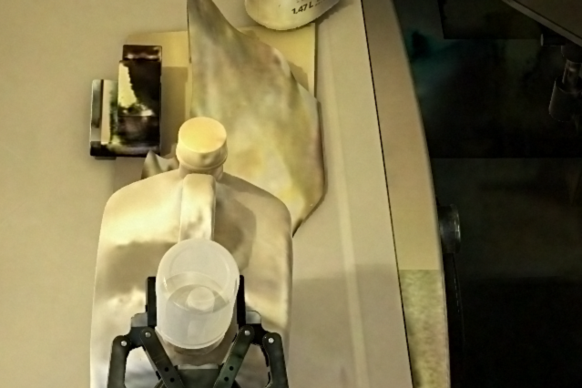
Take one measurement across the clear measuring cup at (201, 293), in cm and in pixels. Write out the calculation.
Real span ≈ 6.2 cm
Endpoints: (155, 292), (236, 294)
Span in pixels = sqrt((236 - 155)^2 + (294 - 292)^2) = 81 px
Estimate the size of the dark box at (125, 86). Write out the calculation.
Real span ≈ 11.3 cm
Endpoints: (125, 156), (126, 44)
Span in pixels = sqrt((126 - 125)^2 + (156 - 44)^2) = 112 px
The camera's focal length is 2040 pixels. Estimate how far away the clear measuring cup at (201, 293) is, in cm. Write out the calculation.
Distance = focal length * real span / span in pixels = 2040 * 6.2 / 81 = 156.1 cm
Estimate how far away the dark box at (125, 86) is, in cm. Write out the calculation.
Distance = focal length * real span / span in pixels = 2040 * 11.3 / 112 = 205.8 cm
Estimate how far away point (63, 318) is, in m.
1.861
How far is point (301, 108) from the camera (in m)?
2.008
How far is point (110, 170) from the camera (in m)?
1.975
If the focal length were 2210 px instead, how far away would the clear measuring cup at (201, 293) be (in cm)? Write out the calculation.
Distance = focal length * real span / span in pixels = 2210 * 6.2 / 81 = 169.2 cm
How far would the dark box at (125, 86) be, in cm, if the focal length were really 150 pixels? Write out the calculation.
Distance = focal length * real span / span in pixels = 150 * 11.3 / 112 = 15.1 cm
